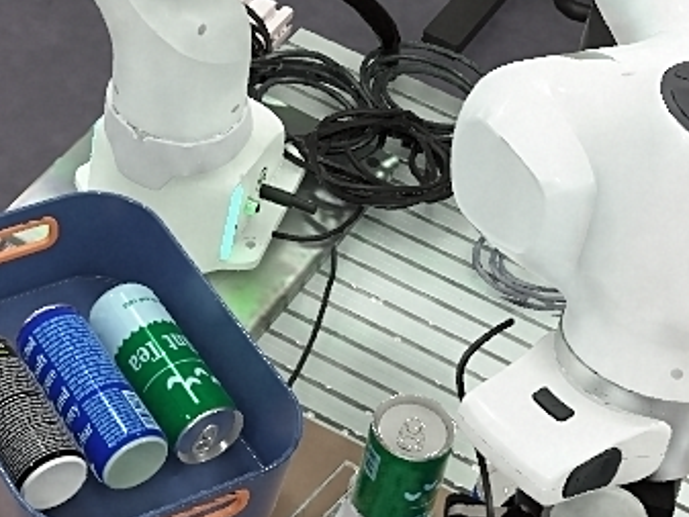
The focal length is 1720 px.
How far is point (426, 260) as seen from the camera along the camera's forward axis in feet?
5.126

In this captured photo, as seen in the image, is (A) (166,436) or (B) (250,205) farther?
(B) (250,205)

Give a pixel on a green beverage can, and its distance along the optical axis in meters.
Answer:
(395, 438), 1.042 meters

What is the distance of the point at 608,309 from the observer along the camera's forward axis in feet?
2.490

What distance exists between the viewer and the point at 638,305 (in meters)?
0.743

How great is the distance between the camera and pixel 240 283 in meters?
1.492

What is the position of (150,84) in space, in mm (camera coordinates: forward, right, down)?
(1350, -152, -136)

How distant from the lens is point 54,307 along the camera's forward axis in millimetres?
1187

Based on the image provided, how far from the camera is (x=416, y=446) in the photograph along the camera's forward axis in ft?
3.406

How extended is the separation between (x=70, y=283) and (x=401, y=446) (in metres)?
0.353

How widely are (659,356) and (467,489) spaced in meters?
0.643

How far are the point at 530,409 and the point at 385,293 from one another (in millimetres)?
754

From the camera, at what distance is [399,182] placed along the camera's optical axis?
1.636 m

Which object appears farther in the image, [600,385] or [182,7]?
[182,7]

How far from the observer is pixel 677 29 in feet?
2.829

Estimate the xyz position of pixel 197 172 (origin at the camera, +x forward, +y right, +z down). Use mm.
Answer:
(1408, -120, -70)

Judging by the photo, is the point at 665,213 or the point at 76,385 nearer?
the point at 665,213

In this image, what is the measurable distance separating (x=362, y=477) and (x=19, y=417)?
229mm
